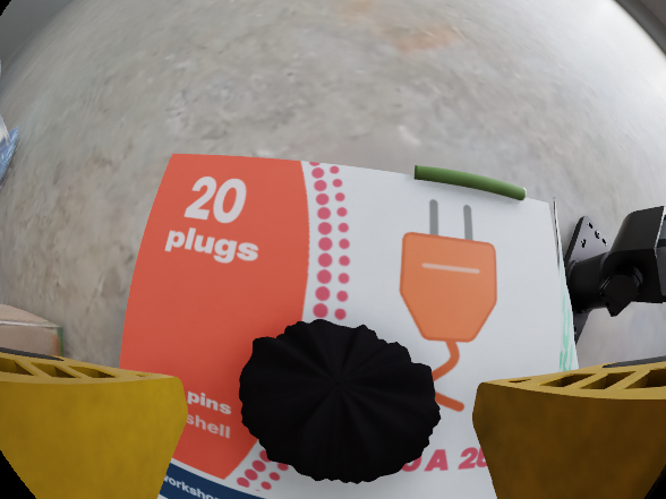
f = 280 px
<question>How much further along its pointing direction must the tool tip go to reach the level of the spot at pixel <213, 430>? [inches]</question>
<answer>0.4</answer>
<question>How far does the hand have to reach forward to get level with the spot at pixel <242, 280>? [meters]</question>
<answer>0.029</answer>
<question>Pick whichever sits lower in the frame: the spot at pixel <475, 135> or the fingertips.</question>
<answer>the fingertips</answer>
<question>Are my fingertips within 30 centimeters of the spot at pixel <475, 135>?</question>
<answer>no</answer>
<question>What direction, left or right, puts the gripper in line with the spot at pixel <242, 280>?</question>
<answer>left</answer>
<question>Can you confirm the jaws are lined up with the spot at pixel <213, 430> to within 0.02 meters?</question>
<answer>no</answer>
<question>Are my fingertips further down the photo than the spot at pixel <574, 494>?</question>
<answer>no</answer>
